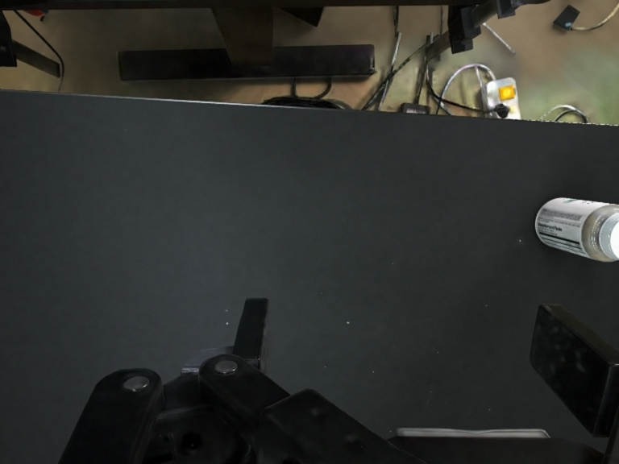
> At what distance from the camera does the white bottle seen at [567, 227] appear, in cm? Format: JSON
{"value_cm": 44.1}
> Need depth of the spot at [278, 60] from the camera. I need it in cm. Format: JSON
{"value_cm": 113.4}
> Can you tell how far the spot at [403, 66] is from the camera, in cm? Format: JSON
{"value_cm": 118.7}
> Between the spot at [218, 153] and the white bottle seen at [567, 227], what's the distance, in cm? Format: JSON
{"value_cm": 32.4}
